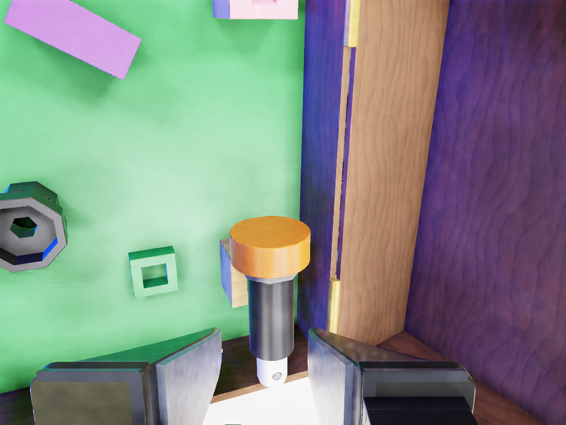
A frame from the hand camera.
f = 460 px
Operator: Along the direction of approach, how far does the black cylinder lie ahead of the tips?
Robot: 9 mm.
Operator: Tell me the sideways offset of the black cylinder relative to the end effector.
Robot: Left by 1 mm.
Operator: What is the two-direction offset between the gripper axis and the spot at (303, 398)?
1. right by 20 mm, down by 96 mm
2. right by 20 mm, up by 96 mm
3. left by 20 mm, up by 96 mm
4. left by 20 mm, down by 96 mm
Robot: 1
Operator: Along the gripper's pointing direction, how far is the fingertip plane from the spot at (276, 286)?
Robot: 8 mm.
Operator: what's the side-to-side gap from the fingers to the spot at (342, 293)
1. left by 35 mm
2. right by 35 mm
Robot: 2
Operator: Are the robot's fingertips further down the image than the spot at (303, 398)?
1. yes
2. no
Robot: 2
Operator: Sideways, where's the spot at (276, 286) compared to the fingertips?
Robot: Right by 4 mm.
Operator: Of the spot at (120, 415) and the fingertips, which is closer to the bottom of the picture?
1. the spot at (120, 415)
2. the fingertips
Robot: 1
